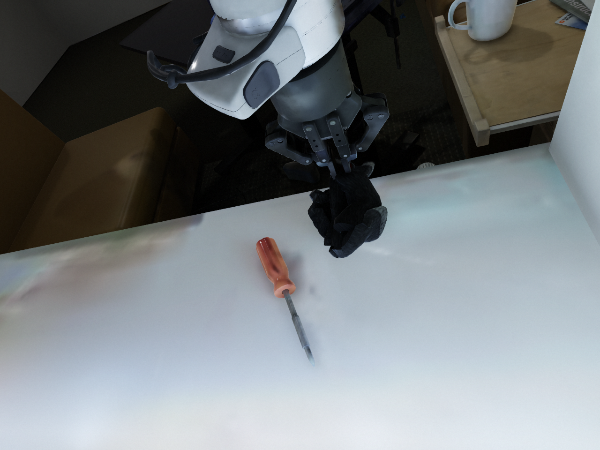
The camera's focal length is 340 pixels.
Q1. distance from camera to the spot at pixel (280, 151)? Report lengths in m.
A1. 0.370 m

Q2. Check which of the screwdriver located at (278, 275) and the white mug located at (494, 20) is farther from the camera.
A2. the white mug

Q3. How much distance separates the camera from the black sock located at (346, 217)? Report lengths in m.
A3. 0.387 m

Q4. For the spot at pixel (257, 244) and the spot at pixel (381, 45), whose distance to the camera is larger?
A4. the spot at pixel (381, 45)

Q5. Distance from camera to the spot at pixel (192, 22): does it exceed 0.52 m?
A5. yes

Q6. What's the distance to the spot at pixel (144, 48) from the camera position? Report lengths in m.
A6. 1.237 m

